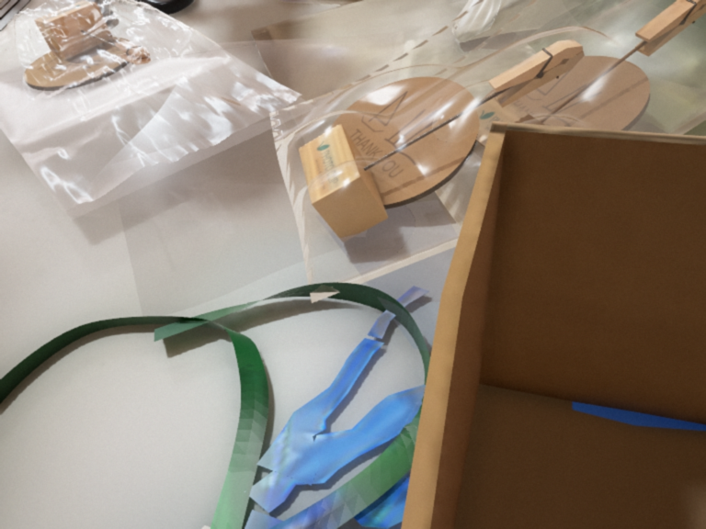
Prompt: depth of the empty clear bag at (174, 275)
Reply in plain English.
Response: The camera is separated from the empty clear bag at (174, 275) by 218 mm.

Prompt: At what distance from the camera does the blue strip at (286, 459) appear? Reply in plain English.
Response: From where the picture was taken, the blue strip at (286, 459) is about 156 mm away.

Prompt: Give the depth of pixel (616, 167) relative to the camera. Reply in plain English.
Response: The depth of pixel (616, 167) is 101 mm.

Prompt: Work out whether pixel (361, 358) or pixel (697, 365) is the more distant one. Reply in plain English.
Response: Of the two, pixel (361, 358) and pixel (697, 365), the farther is pixel (361, 358).

